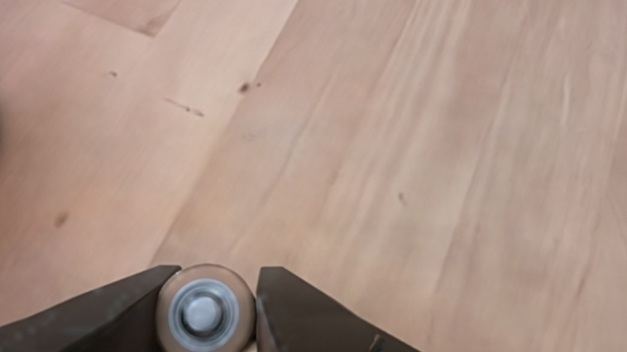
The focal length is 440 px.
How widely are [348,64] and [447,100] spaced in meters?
0.04

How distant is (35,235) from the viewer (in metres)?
0.15

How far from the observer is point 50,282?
5.66 inches

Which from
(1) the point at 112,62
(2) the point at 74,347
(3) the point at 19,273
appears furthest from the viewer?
(1) the point at 112,62

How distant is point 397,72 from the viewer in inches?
7.31

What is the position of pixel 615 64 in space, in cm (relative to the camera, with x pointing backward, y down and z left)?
(-19.5, -4.7, -12.5)

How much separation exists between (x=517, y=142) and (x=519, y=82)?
28 millimetres

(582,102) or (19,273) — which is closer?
(19,273)

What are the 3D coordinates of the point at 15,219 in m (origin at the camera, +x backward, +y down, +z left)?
(-0.151, 0.016, 0.108)

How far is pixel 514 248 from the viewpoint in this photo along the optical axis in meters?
0.16

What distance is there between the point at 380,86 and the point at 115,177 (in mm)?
111

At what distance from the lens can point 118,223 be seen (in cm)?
15.3

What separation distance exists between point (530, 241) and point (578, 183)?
0.03 metres

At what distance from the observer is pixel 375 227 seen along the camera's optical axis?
160 millimetres

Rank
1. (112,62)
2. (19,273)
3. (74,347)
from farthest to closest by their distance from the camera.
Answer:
(112,62) → (19,273) → (74,347)

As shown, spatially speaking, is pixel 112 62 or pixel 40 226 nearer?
pixel 40 226

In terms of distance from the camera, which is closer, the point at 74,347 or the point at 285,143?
the point at 74,347

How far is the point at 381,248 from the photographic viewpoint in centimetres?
15.8

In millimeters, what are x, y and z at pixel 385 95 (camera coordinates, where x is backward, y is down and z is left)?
(-181, -33, -29)

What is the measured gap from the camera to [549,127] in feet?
0.59

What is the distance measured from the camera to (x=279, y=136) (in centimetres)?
17.1

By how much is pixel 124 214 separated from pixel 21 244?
1.45 inches

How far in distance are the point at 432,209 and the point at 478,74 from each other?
6.4 centimetres
